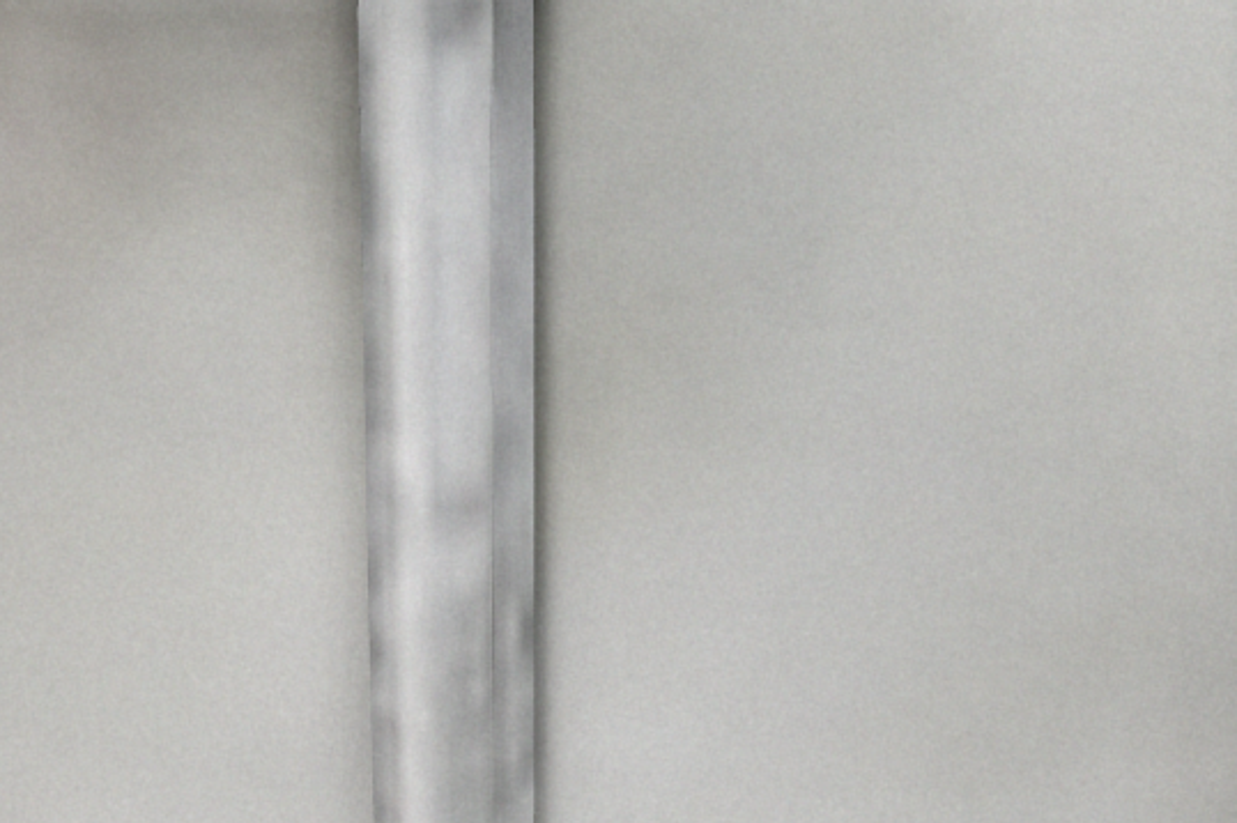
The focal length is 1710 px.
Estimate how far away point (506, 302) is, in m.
0.12
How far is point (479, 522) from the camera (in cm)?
12.5
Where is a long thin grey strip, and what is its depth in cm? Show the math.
Location: (415, 362)
Endpoints: (367, 551), (532, 551)
Size in pixels = 532 − 367 = 165 px
True size ≈ 1.2 cm
Depth = focal length × true size ÷ size in pixels = 1710 × 1.2 ÷ 165 = 12.4 cm
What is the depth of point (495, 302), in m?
0.12
